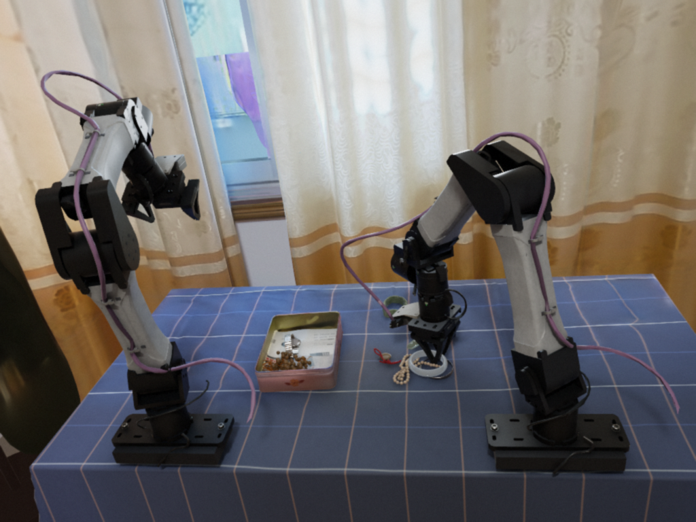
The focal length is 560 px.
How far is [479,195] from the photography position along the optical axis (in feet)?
2.478

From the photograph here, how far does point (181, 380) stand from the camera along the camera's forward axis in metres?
0.903

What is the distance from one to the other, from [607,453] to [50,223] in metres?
0.822

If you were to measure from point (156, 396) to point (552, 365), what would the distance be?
0.622 metres

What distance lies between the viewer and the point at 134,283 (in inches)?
31.26

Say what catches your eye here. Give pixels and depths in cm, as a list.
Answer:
- brown wooden prayer beads (285,357): 112.4 cm
- white jade bangle (419,355): 110.2 cm
- metal tin box (292,380): 106.0 cm

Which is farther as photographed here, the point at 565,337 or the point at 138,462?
the point at 138,462

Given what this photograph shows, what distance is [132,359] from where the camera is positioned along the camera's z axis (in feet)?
2.752

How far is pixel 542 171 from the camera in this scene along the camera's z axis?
74.8cm

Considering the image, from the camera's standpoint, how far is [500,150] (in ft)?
2.580

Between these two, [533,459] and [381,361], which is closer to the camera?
[533,459]

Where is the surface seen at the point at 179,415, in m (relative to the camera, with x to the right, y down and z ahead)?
(-0.278, 0.254, 0.914)

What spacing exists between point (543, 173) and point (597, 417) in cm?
39.3

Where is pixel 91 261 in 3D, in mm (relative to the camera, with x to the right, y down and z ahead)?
(-332, 0, 718)

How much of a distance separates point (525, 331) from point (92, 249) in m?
0.584

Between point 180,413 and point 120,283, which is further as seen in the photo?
point 180,413

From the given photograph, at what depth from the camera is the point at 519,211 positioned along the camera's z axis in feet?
2.389

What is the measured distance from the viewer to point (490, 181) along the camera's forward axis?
72.7 cm
